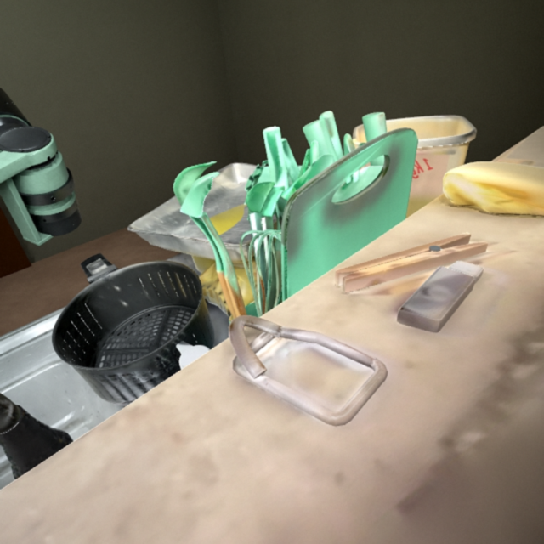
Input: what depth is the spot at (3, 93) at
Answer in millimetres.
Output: 586 millimetres
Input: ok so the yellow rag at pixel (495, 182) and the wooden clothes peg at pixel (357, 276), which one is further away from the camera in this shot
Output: The yellow rag
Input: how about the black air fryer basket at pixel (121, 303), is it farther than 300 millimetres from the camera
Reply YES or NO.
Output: YES
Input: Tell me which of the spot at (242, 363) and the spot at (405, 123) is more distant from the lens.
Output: The spot at (405, 123)
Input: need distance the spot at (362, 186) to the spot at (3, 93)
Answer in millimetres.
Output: 604 millimetres
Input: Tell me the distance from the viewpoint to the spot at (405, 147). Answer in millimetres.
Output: 326 millimetres
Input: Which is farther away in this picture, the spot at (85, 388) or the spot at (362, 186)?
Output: The spot at (85, 388)
